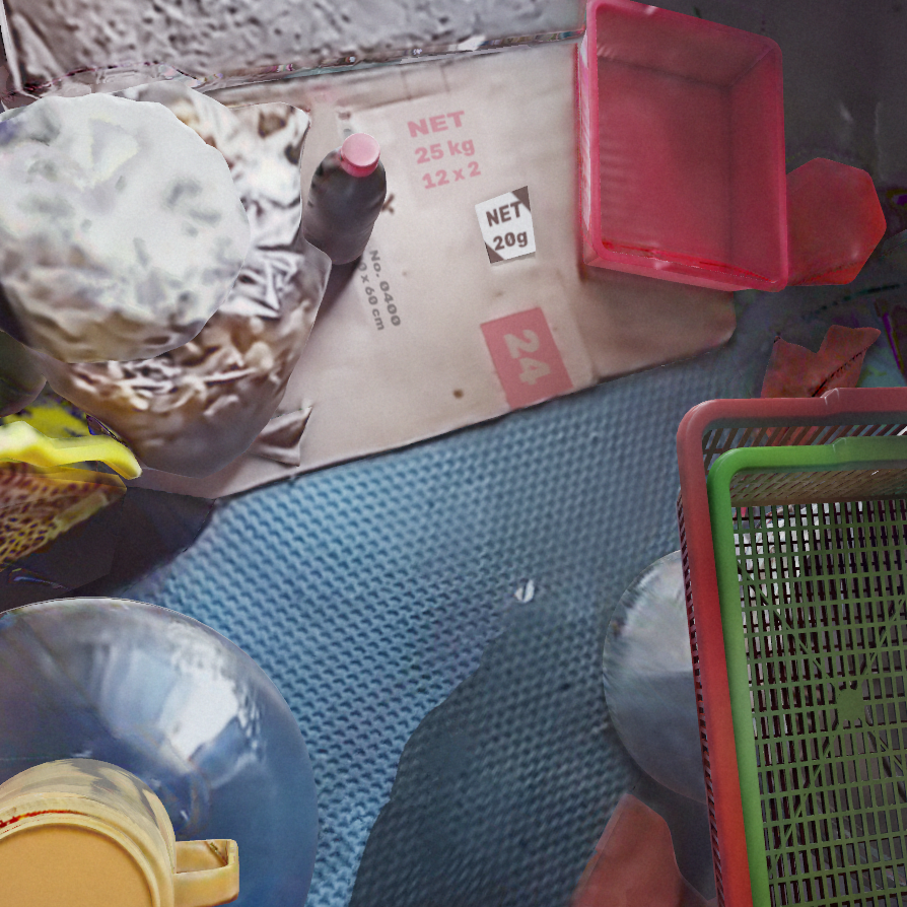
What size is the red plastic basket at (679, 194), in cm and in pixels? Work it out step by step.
True size ≈ 29.0 cm
Edges: (680, 13), (686, 283)
Apparent size = √((686 − 680)² + (283 − 13)²) = 270 px
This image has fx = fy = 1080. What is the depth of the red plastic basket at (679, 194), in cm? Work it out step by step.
Distance from the camera = focal length × true size / apparent size = 1080 × 29.0 / 270 = 116.0 cm
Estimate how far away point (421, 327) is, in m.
1.066
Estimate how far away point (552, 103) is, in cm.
117.3
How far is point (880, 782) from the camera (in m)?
0.651
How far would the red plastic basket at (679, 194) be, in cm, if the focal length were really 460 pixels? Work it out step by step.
Distance from the camera = focal length × true size / apparent size = 460 × 29.0 / 270 = 49.4 cm
